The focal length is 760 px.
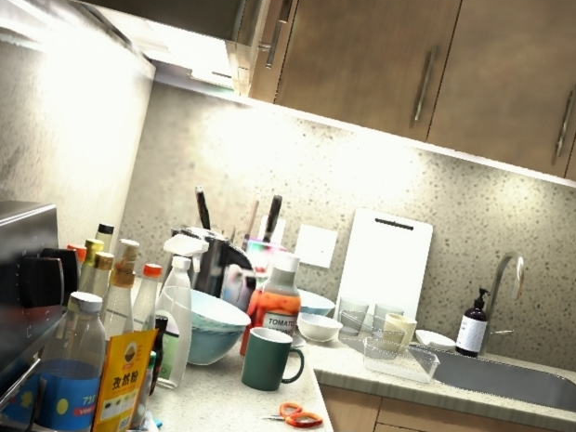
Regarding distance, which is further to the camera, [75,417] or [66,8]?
[66,8]

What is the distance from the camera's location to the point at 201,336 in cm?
155.2

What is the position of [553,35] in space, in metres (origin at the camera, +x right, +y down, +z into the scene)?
(0.725, -0.493, 2.049)

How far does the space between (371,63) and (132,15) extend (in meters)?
1.17

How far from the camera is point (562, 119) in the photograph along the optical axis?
207.2 centimetres

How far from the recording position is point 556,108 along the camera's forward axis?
2.07m

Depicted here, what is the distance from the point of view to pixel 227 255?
5.975 ft

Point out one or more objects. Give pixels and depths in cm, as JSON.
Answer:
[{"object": "cabinet door", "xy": [388, 21], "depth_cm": 202.1}, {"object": "green mug", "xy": [278, 345], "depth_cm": 152.2}]

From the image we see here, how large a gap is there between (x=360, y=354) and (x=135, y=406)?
945 millimetres

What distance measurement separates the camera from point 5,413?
826 millimetres

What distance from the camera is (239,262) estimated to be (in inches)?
71.83

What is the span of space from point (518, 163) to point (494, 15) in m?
0.41

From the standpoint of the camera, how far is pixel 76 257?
890 mm

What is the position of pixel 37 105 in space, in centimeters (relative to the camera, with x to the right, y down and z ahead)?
(-37.1, -16.4, 116.7)

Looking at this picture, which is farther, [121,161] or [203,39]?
[121,161]

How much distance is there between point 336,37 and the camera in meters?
2.02

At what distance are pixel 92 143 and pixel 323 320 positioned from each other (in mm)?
846

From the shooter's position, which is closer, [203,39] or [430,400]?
[203,39]
